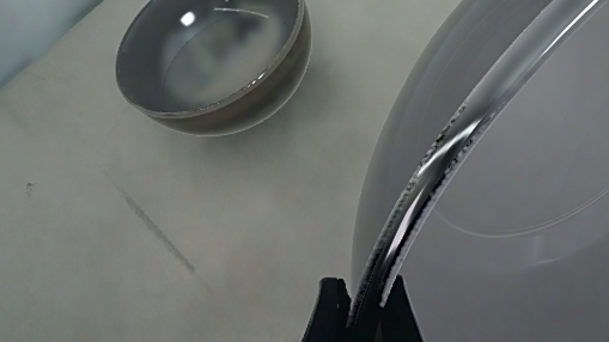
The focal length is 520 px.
depth at the small grey bowl at column 261, row 42 (cm): 37.5
measured distance the point at column 232, row 116 to the small grey bowl at column 261, row 42 (cm): 8.1
distance camera to the point at column 48, row 340 (cm): 36.2
distance from the point at column 48, row 340 to the point at column 263, row 272 (cm): 15.2
the point at column 308, row 129 camera distance (cm): 36.3
the point at column 415, row 177 depth value (cm): 8.0
the point at column 263, row 272 z-depth (cm): 32.4
